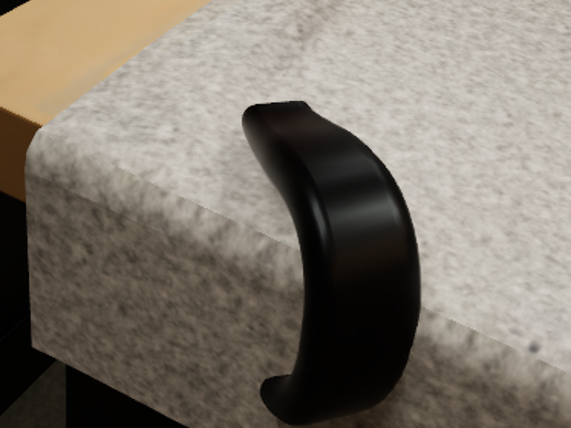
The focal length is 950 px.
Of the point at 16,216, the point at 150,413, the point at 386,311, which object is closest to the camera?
the point at 386,311

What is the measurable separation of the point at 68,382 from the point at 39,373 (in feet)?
2.677

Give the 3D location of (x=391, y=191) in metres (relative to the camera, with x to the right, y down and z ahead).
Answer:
(0.021, -0.004, 0.188)

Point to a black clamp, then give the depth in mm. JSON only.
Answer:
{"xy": [371, 314], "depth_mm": 184}

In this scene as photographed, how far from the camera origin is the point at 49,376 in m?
1.098

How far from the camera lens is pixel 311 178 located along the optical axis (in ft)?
0.611

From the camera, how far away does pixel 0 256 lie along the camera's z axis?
0.940 meters

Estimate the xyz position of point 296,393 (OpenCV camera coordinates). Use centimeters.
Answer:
(0.2, 3.8, 19.8)

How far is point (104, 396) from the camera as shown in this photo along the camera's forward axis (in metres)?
0.304

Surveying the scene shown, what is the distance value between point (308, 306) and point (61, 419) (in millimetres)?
928

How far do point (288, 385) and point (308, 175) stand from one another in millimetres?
48

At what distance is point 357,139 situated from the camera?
0.201 m

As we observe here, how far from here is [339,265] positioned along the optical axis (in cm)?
18.0

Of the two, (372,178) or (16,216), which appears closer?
(372,178)

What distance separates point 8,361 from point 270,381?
2.799ft

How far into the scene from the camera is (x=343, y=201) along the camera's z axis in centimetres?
18.4

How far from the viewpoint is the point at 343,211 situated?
0.600 ft
